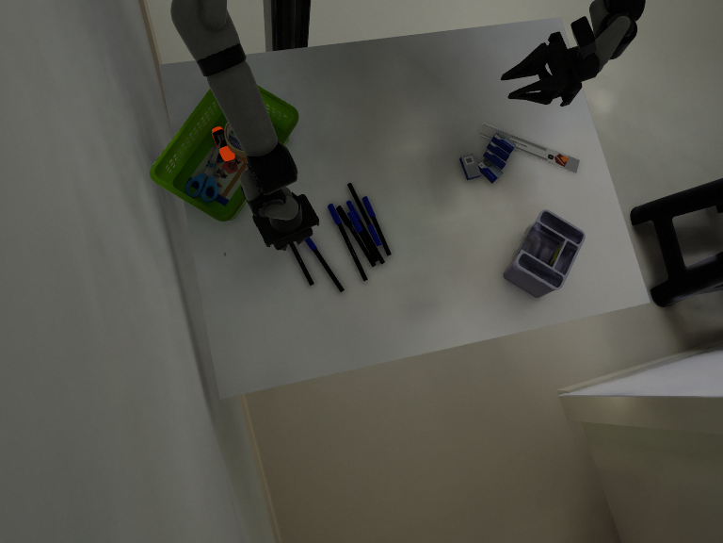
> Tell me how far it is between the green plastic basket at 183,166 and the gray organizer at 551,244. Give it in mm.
752 millimeters or so.
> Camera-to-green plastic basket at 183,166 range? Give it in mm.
1065 millimeters from the camera.
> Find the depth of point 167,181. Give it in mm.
Roughly 1031 millimeters.
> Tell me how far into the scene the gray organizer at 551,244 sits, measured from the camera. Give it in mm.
The camera is 1090 millimeters from the gray organizer at 551,244.
